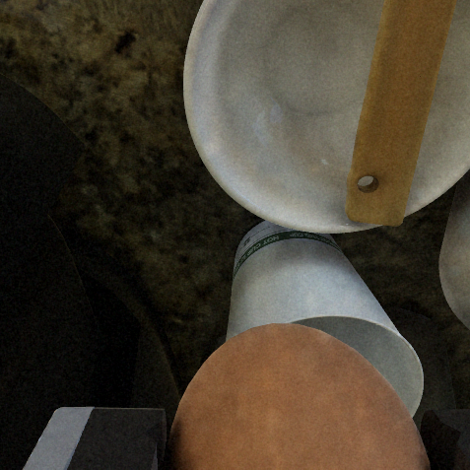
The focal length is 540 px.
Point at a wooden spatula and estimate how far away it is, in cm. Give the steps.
Pixel: (376, 147)
Endpoints: (363, 99), (428, 115)
Size in the image = sqrt((428 - 363)^2 + (115 - 99)^2) = 67 px
Actual size ≈ 2.6 cm
Distance from the camera = focal length * actual size / size in the image = 540 * 2.6 / 67 = 21.0 cm
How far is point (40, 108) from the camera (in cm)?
22.4
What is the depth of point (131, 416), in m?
0.071
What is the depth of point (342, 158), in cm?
26.4
